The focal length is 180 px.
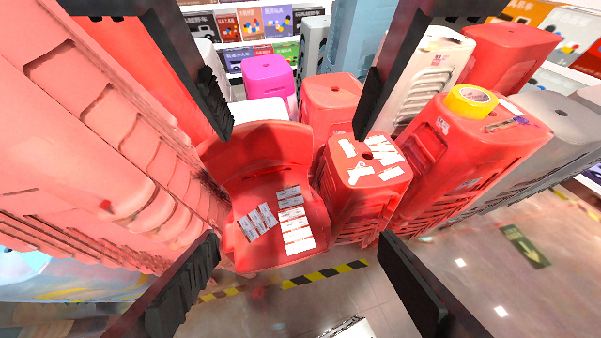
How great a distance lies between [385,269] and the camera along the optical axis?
9.9cm

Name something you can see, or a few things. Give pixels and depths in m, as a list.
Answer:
- white label [290,199]: 0.671 m
- stool [527,139]: 0.533 m
- red chair [277,144]: 0.566 m

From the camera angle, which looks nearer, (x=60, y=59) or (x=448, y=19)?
(x=448, y=19)

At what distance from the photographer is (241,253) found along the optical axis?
1.846 feet

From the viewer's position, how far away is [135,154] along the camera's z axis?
1.246 ft

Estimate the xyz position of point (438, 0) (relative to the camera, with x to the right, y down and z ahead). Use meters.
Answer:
(0.046, -0.057, 0.060)

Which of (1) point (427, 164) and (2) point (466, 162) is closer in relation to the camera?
(2) point (466, 162)

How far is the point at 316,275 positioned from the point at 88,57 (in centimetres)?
130.6

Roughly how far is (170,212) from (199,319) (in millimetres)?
1003

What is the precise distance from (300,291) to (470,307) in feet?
3.287

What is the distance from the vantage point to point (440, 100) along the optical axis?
645 mm

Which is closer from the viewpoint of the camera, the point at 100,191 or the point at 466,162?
the point at 100,191

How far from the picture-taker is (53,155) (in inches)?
9.86

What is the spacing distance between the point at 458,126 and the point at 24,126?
0.927 meters

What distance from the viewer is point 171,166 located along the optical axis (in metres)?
0.481

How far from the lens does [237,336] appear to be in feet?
3.225

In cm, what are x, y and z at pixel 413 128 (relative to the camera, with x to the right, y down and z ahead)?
(47.8, -17.3, 75.9)

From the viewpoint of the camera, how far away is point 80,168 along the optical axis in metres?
0.274
